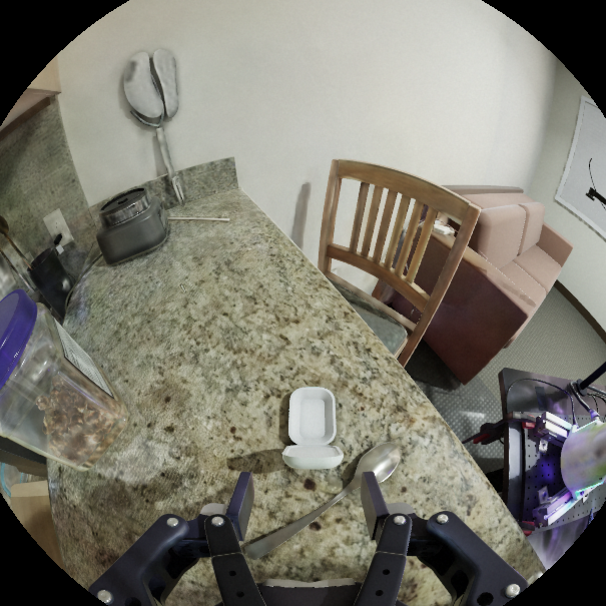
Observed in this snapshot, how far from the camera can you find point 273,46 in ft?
1.370

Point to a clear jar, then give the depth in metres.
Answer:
[68, 411], 0.132 metres

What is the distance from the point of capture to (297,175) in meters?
0.761

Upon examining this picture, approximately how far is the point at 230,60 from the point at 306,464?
83.3 centimetres

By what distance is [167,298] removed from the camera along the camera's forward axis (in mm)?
349

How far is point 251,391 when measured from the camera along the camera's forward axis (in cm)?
24.7

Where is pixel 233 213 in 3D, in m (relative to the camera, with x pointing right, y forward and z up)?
(-0.166, 0.548, 0.215)

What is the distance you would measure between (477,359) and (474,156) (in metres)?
1.187

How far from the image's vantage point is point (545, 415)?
1.046 ft

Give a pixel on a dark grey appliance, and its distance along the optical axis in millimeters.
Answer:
[121,232], 392 millimeters

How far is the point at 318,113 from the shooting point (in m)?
0.628

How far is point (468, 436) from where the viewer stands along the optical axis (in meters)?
0.971

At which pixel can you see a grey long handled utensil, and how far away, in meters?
[151,100], 0.387 meters

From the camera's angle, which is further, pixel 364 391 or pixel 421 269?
pixel 421 269

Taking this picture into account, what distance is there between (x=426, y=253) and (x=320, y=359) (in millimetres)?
1065

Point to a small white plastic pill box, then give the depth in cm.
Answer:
(318,431), 21.3 cm

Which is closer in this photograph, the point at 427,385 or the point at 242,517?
the point at 242,517

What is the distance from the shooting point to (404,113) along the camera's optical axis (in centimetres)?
72.7

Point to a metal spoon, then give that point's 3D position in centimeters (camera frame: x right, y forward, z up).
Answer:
(387, 461), at (7.5, 17.8, -14.1)

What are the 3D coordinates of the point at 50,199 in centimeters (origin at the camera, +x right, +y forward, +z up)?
(-70.3, 37.7, 29.4)

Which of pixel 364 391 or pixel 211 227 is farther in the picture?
pixel 211 227

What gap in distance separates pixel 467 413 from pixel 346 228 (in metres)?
1.193

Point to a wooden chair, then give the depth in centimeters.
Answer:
[455,207], 49.6 centimeters
